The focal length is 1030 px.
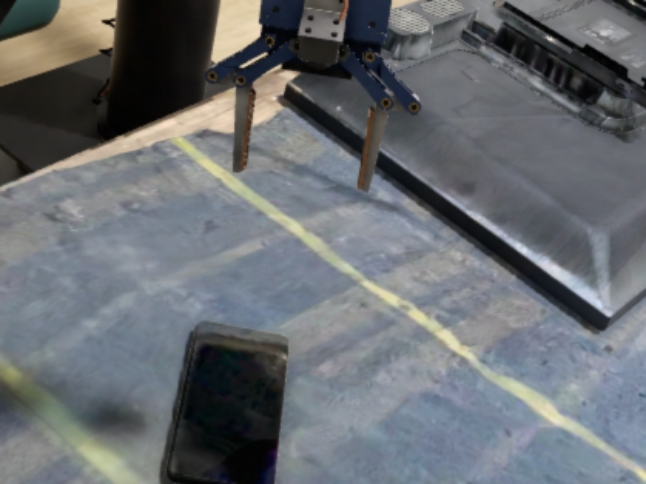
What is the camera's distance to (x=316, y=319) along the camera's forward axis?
878 mm

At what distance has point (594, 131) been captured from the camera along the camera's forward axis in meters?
1.125

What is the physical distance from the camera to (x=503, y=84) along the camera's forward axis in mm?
1161

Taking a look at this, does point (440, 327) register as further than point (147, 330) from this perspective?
Yes

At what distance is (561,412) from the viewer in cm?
85.7

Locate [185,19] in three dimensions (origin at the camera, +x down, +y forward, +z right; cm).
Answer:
(-33.8, 157.3, -20.8)

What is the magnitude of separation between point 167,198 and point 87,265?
121 mm

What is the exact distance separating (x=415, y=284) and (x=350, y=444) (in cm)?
20.6

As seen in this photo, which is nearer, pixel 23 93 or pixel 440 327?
pixel 440 327

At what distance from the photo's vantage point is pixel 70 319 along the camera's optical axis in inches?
32.20

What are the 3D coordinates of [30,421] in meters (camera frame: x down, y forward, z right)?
(0.128, 0.736, -0.208)

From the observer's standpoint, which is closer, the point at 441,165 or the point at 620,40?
the point at 441,165

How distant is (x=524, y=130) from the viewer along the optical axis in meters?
1.095

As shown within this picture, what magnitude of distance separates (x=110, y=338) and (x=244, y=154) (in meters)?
0.217

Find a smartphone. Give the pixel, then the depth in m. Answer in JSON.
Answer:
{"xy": [233, 455], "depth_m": 0.739}

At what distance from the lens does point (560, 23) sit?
1235 millimetres

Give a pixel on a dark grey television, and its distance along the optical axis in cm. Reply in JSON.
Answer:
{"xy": [545, 94], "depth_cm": 116.1}

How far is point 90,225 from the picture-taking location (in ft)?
2.973

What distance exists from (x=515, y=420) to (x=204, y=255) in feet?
0.995
